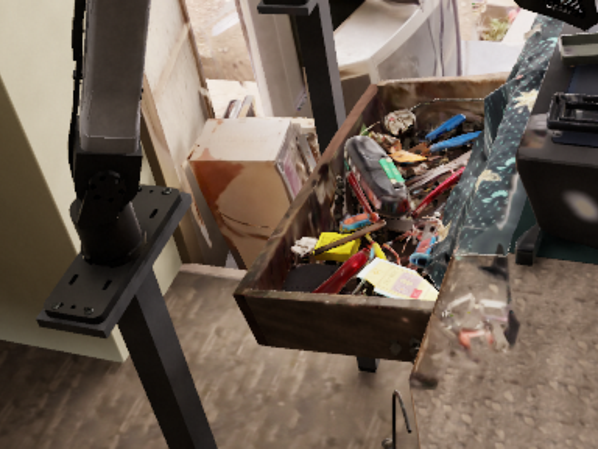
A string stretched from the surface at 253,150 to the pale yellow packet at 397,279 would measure 4 ft.
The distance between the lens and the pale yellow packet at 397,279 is 3 ft.
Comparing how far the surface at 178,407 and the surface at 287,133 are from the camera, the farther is the surface at 287,133.
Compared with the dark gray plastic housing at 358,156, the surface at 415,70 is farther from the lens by 5 ft.
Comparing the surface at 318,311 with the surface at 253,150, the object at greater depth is the surface at 253,150.
